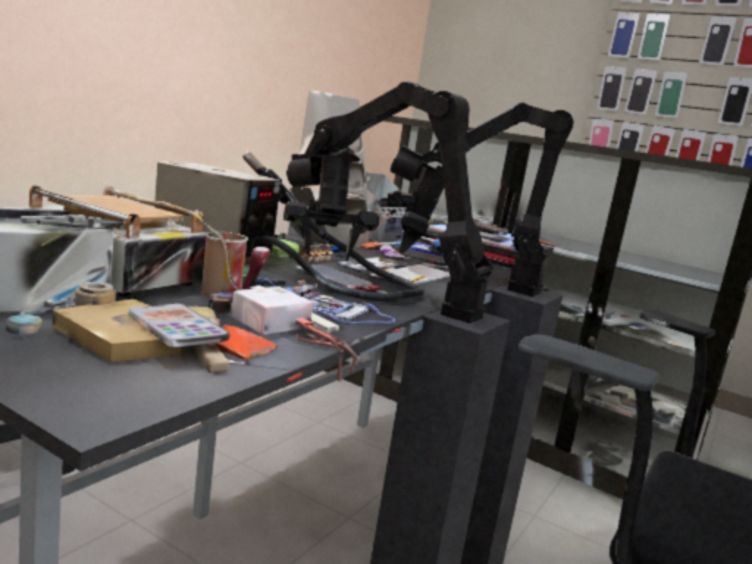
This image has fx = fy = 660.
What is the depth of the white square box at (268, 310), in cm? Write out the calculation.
True size ≈ 12.5 cm
Edges: (232, 314), (312, 306)
Size in pixels = √((312 − 232)² + (314 − 306)²) = 80 px
Distance from the camera = focal length × true size / size in pixels = 660 × 12.5 / 80 = 103.1 cm
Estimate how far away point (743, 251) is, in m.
1.858
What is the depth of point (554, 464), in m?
2.261
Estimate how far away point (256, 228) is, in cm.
139.1
